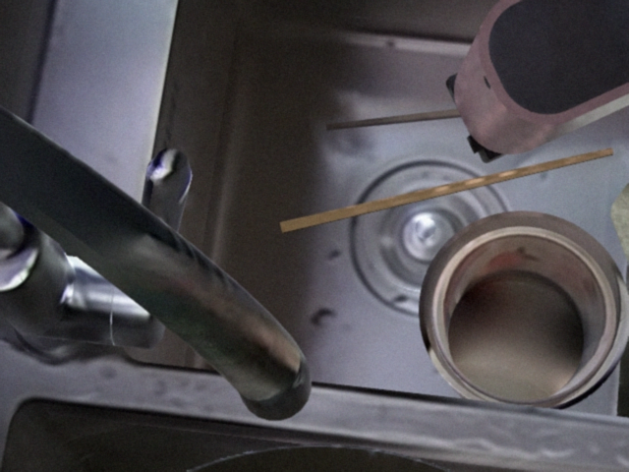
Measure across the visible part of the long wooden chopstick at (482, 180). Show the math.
Physical span ≈ 23.3 cm
Opposite edges: (281, 227), (613, 151)
Span in the image = √((613 - 281)² + (227 - 151)²) = 341 px
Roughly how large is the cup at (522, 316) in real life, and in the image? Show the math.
Physical span ≈ 11.4 cm
Opposite edges: (442, 356), (605, 275)
Span in the image = √((605 - 442)² + (356 - 275)²) = 182 px
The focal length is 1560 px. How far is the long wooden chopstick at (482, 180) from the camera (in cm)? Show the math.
Distance from the camera = focal length × physical span / span in the image = 1560 × 23.3 / 341 = 106.6 cm
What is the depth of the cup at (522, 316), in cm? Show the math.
Distance from the camera = focal length × physical span / span in the image = 1560 × 11.4 / 182 = 97.7 cm
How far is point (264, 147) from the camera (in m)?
1.086
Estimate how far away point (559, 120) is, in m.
0.535
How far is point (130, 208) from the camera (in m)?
0.476
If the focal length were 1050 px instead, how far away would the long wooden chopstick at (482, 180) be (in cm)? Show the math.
Distance from the camera = focal length × physical span / span in the image = 1050 × 23.3 / 341 = 71.7 cm
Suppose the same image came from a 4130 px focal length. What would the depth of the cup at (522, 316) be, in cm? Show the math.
Distance from the camera = focal length × physical span / span in the image = 4130 × 11.4 / 182 = 258.7 cm
